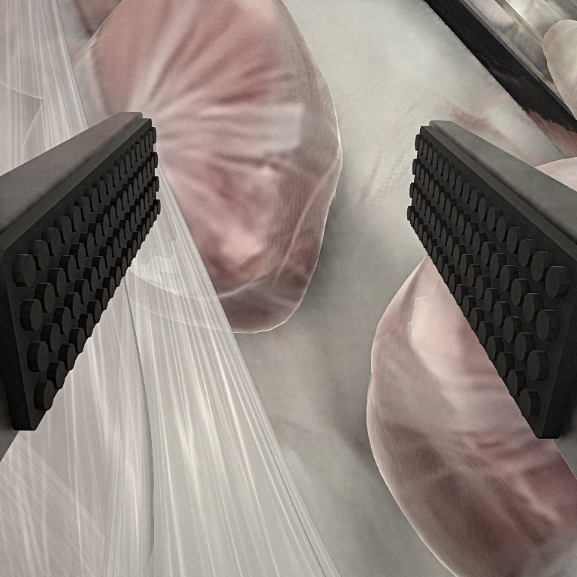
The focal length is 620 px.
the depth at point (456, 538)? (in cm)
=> I'd estimate 17.8 centimeters.
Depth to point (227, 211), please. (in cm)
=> About 18.2 centimeters.
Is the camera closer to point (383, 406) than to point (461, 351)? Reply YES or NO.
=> NO
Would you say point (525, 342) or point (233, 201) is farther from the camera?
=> Point (233, 201) sits farther back.
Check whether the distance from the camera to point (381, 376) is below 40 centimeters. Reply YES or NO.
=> YES
